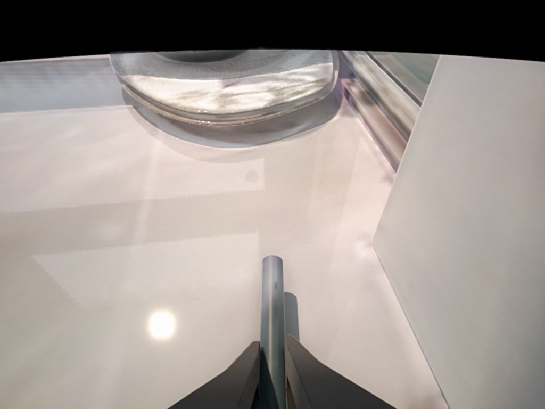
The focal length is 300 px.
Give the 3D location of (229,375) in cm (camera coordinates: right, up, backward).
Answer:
(-1.1, -4.4, -7.8)

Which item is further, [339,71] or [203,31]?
[339,71]

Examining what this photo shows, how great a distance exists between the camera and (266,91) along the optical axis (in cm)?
26.9

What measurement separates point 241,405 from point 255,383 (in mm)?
29

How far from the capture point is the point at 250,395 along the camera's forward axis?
0.262ft

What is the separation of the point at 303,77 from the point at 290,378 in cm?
26.8

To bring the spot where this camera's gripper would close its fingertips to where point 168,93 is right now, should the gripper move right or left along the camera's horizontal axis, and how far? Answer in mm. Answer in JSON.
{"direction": "left", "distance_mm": 91}

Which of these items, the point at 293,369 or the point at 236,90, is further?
the point at 236,90

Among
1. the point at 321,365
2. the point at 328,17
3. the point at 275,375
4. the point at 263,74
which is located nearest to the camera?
the point at 328,17

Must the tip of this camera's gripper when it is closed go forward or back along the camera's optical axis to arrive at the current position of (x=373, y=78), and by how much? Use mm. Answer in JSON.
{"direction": "forward", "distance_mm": 162}

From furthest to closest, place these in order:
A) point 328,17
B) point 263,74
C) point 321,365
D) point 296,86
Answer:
point 263,74
point 296,86
point 321,365
point 328,17

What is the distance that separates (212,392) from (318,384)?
2.4 cm

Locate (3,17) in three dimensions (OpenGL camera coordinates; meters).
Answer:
(-0.016, 0.011, -0.018)

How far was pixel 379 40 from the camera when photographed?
18 mm

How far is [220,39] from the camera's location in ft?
0.060

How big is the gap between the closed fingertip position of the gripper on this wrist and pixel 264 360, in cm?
0.5

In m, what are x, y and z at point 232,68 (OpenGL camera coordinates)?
(-0.043, 0.145, -0.320)

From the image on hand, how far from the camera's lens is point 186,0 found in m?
0.017

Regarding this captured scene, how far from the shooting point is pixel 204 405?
61mm

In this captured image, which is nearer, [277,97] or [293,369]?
[293,369]

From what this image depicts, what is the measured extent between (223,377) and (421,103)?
0.805 ft

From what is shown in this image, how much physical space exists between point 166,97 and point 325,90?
0.474 ft

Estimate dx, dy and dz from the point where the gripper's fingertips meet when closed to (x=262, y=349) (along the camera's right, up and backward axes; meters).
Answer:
(-0.004, 0.002, 0.001)

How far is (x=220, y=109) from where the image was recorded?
0.242 m

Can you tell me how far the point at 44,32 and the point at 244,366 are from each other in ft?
0.285

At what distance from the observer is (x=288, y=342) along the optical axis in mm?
101

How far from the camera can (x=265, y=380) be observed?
106 millimetres
